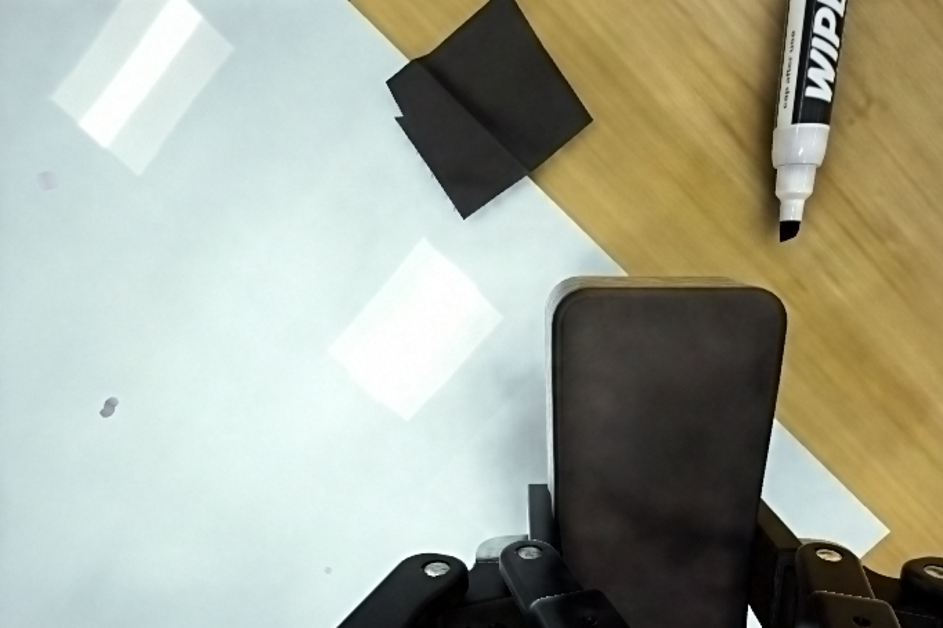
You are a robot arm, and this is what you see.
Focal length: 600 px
Calculate the end-effector-frame translation, excluding approach, that aligns the gripper with the black tape at <480, 141>. Roughly is fine.
Answer: left by 5 cm / up by 11 cm
Calculate the end-effector-frame translation, excluding approach, that aligns the gripper with the marker at <801, 80>. Roughly is fine.
Answer: right by 5 cm / up by 12 cm
How much approach distance remains between the fingertips and the marker at <801, 80>? Roughly is fine.
Answer: 5 cm
